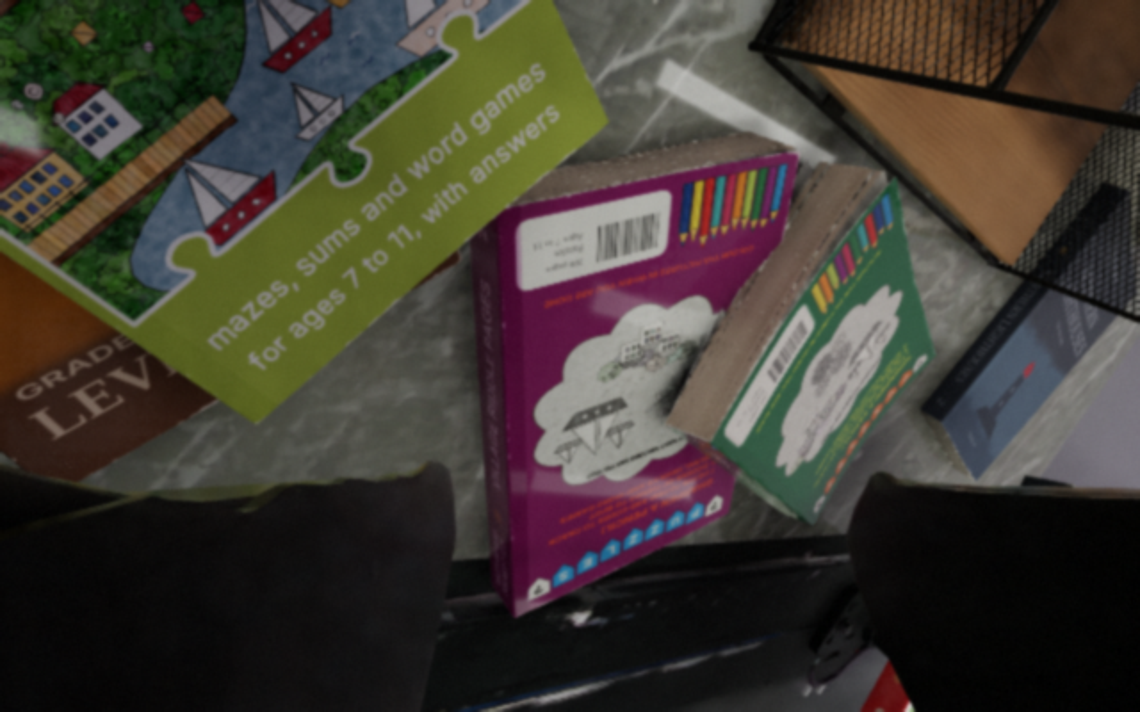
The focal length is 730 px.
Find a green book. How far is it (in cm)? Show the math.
Position in the image: (745, 410)
Edges: (744, 483), (901, 202)
Apparent size = √((901 − 744)² + (483 − 202)²) = 322 px
Physical size ≈ 14.1 cm
Distance = focal length × physical size / apparent size = 730 × 14.1 / 322 = 32.0 cm
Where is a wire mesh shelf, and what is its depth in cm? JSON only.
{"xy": [943, 75], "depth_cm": 33.2}
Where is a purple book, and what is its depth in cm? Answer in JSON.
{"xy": [588, 476], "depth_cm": 31.1}
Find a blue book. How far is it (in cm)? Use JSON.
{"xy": [1017, 378], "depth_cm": 56.1}
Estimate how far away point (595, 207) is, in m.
0.244
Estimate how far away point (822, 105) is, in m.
0.311
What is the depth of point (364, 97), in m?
0.170
